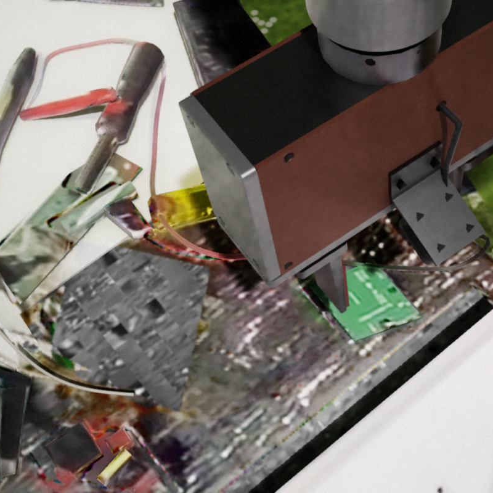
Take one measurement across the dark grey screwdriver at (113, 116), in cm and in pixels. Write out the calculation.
Real span: about 2.1 cm
Opposite edges: (102, 111), (132, 125)
Span in pixels = sqrt((132 - 102)^2 + (125 - 111)^2) = 33 px
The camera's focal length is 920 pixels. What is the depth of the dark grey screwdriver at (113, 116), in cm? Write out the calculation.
Distance = focal length * real span / span in pixels = 920 * 2.1 / 33 = 58.5 cm
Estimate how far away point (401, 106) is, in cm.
34.4
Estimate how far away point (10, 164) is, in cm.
61.8
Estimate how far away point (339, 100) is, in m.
0.329
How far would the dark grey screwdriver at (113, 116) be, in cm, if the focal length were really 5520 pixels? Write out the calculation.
Distance = focal length * real span / span in pixels = 5520 * 2.1 / 33 = 351.3 cm
